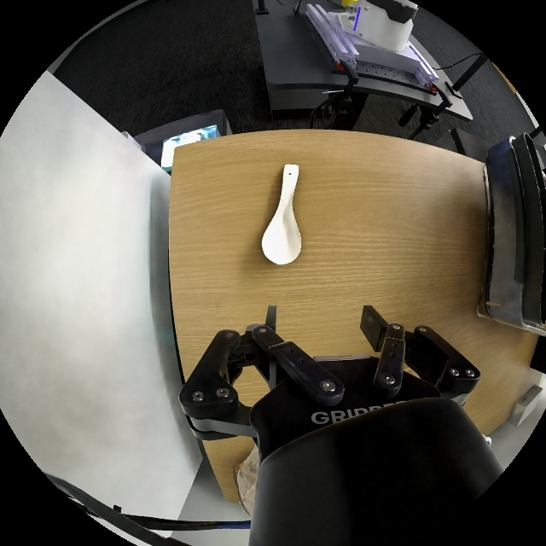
Comparing how far point (x=195, y=71) and point (x=98, y=285) are from the camera, the nearer is point (x=98, y=285).
Comparing how far the white spoon located at (x=285, y=250) and point (x=247, y=107) are from the camera, the nearer is the white spoon located at (x=285, y=250).
Comparing how far point (x=267, y=336) and the dish rack located at (x=500, y=281) are from the camera, the nearer is point (x=267, y=336).
Comparing how far point (x=200, y=189) and point (x=296, y=113) are from the camera, the nearer is point (x=200, y=189).
The distance between the camera and point (x=498, y=293) comes out to 170 mm.
Straight-line distance, the white spoon located at (x=285, y=250) to the dish rack located at (x=500, y=281): 316 mm.
